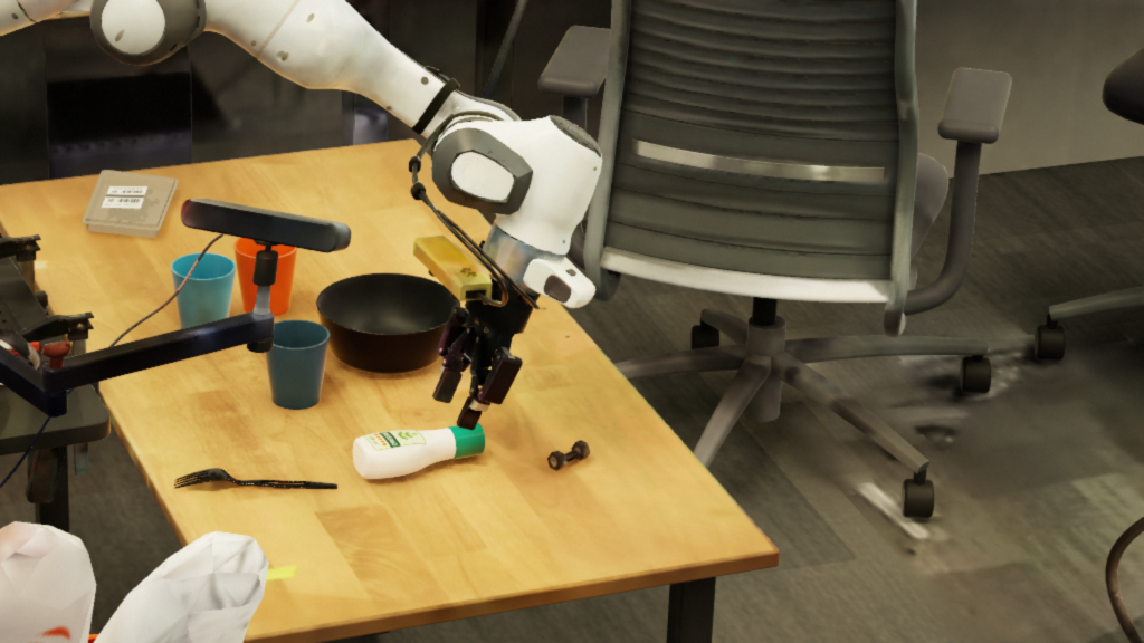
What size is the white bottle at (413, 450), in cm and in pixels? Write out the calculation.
True size: about 11.6 cm
Edges: (353, 458), (455, 446)
Apparent size = sqrt((455 - 353)^2 + (458 - 446)^2) = 103 px
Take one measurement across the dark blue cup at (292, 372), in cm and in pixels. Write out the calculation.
True size: about 10.5 cm
Edges: (288, 409), (300, 320)
Apparent size = sqrt((300 - 288)^2 + (409 - 320)^2) = 90 px
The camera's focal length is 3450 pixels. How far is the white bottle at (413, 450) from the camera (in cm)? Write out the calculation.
Depth = focal length * true size / apparent size = 3450 * 11.6 / 103 = 388.5 cm
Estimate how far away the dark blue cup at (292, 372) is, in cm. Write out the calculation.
Depth = focal length * true size / apparent size = 3450 * 10.5 / 90 = 402.5 cm
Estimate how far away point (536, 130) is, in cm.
374.2
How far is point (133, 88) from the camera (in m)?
5.563
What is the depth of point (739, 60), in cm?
495.5
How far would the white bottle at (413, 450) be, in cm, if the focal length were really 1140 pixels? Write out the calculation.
Depth = focal length * true size / apparent size = 1140 * 11.6 / 103 = 128.4 cm
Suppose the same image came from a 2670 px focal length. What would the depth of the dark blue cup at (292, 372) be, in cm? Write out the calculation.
Depth = focal length * true size / apparent size = 2670 * 10.5 / 90 = 311.5 cm
